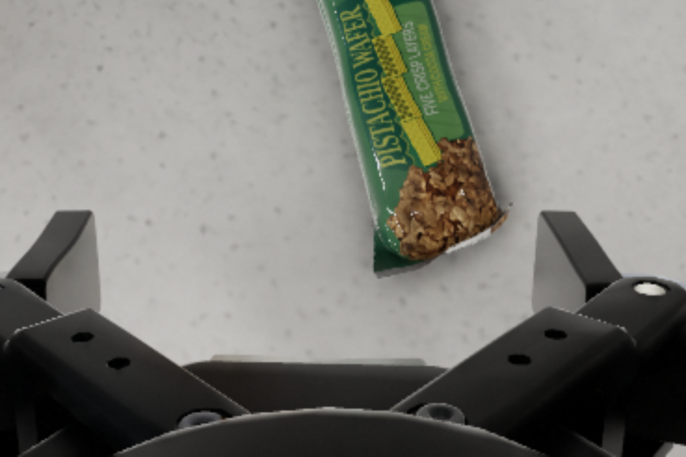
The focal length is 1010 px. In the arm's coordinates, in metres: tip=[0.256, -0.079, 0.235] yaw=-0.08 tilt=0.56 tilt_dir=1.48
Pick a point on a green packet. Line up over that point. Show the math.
Green packet: pixel (421, 125)
Spot straight below the gripper: (313, 315)
Gap right in the image ≈ 0.037 m
Gap up in the image ≈ 0.063 m
Image right, in the arm's axes = (cos(yaw), sin(yaw)) = (cos(-0.08), sin(-0.08)) = (0.997, -0.080)
Image up, in the arm's axes = (-sin(yaw), cos(yaw)) = (0.080, 0.997)
Move = gap right × image right + gap up × image up = 0.037 × (0.997, -0.080) + 0.063 × (0.080, 0.997) = (0.042, 0.060) m
Goal = tip + move = (0.256, -0.079) + (0.042, 0.060) = (0.298, -0.019) m
Distance to move = √(0.042² + 0.060²) = 0.073 m
Lined up before the move (within 0.02 m)? 0.073 ≥ 0.02, so no
